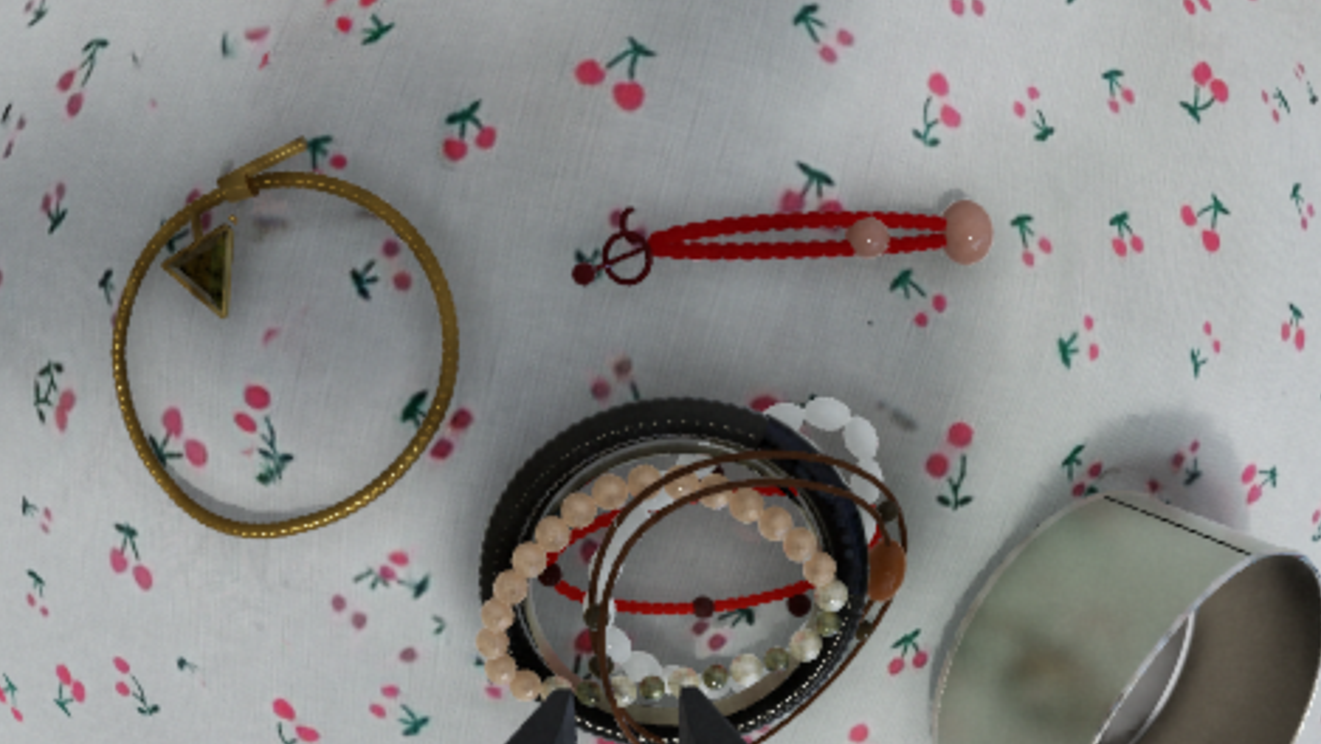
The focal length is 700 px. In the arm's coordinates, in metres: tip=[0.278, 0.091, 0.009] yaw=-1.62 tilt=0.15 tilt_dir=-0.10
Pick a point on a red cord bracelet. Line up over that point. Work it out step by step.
Red cord bracelet: at (973, 229)
Spot straight below the gripper: (626, 644)
Error right in the image ≈ 0.070 m
Error up in the image ≈ 0.085 m
Image right, in the arm's axes = (cos(yaw), sin(yaw)) = (cos(-1.62), sin(-1.62)) = (-0.049, -0.999)
Image up, in the arm's axes = (-sin(yaw), cos(yaw)) = (0.999, -0.049)
Move = error right × image right + error up × image up = 0.070 × (-0.049, -0.999) + 0.085 × (0.999, -0.049) = (0.081, -0.074) m
Goal = tip + move = (0.278, 0.091) + (0.081, -0.074) = (0.359, 0.017) m
Length of the move = √(0.081² + (-0.074)²) = 0.110 m
Lined up already (within 0.02 m)? 0.110 ≥ 0.02, so no
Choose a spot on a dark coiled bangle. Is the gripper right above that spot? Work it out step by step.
Dark coiled bangle: at (711, 412)
Spot straight below the gripper: (626, 644)
Error right in the image ≈ 0.017 m
Error up in the image ≈ 0.048 m
Image right, in the arm's axes = (cos(yaw), sin(yaw)) = (cos(-1.62), sin(-1.62)) = (-0.049, -0.999)
Image up, in the arm's axes = (-sin(yaw), cos(yaw)) = (0.999, -0.049)
Move = error right × image right + error up × image up = 0.017 × (-0.049, -0.999) + 0.048 × (0.999, -0.049) = (0.047, -0.019) m
Goal = tip + move = (0.278, 0.091) + (0.047, -0.019) = (0.325, 0.072) m
Length of the move = √(0.047² + (-0.019)²) = 0.051 m
Lined up (within 0.02 m)? 0.051 ≥ 0.02, so no
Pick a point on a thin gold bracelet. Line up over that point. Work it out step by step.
Thin gold bracelet: at (212, 252)
Spot straight below the gripper: (626, 644)
Error right in the image ≈ -0.076 m
Error up in the image ≈ 0.083 m
Image right, in the arm's axes = (cos(yaw), sin(yaw)) = (cos(-1.62), sin(-1.62)) = (-0.049, -0.999)
Image up, in the arm's axes = (-sin(yaw), cos(yaw)) = (0.999, -0.049)
Move = error right × image right + error up × image up = -0.076 × (-0.049, -0.999) + 0.083 × (0.999, -0.049) = (0.087, 0.072) m
Goal = tip + move = (0.278, 0.091) + (0.087, 0.072) = (0.365, 0.163) m
Length of the move = √(0.087² + 0.072²) = 0.113 m
Lined up already (within 0.02 m)? 0.113 ≥ 0.02, so no
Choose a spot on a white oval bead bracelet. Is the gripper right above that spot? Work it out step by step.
White oval bead bracelet: at (815, 410)
Spot straight below the gripper: (626, 644)
Error right in the image ≈ 0.038 m
Error up in the image ≈ 0.047 m
Image right, in the arm's axes = (cos(yaw), sin(yaw)) = (cos(-1.62), sin(-1.62)) = (-0.049, -0.999)
Image up, in the arm's axes = (-sin(yaw), cos(yaw)) = (0.999, -0.049)
Move = error right × image right + error up × image up = 0.038 × (-0.049, -0.999) + 0.047 × (0.999, -0.049) = (0.045, -0.040) m
Goal = tip + move = (0.278, 0.091) + (0.045, -0.040) = (0.323, 0.051) m
Length of the move = √(0.045² + (-0.040)²) = 0.060 m
Lined up (within 0.02 m)? 0.060 ≥ 0.02, so no
